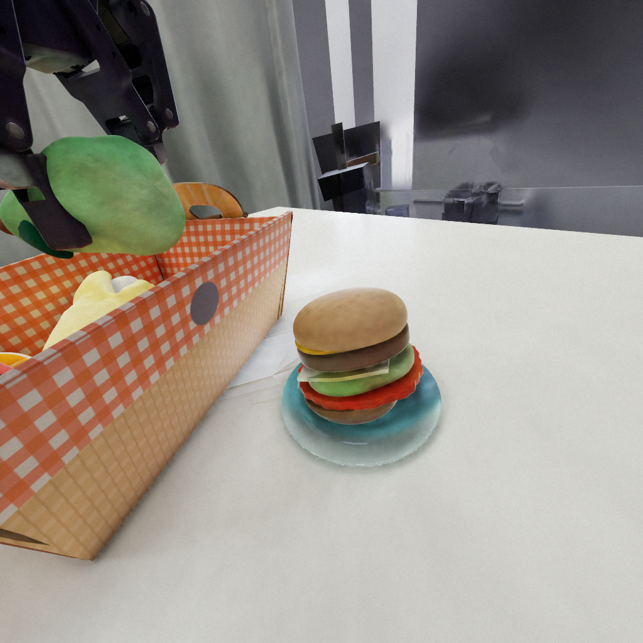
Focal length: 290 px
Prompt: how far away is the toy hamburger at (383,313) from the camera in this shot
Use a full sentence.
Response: The camera's distance to the toy hamburger at (383,313) comes out to 151 millimeters.

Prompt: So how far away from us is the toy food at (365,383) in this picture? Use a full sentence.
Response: The scene depth at the toy food at (365,383) is 158 millimeters.

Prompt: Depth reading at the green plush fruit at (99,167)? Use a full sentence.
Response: The z-distance from the camera to the green plush fruit at (99,167) is 124 millimeters.

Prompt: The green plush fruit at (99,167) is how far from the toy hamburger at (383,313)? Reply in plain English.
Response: Straight-line distance, the toy hamburger at (383,313) to the green plush fruit at (99,167): 142 millimeters.

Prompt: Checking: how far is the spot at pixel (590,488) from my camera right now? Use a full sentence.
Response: Measured from the camera, the spot at pixel (590,488) is 132 millimeters away.

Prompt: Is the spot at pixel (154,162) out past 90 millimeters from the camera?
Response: Yes

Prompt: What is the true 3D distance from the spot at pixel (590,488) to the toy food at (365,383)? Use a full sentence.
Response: The distance separating the spot at pixel (590,488) and the toy food at (365,383) is roughly 109 millimeters.

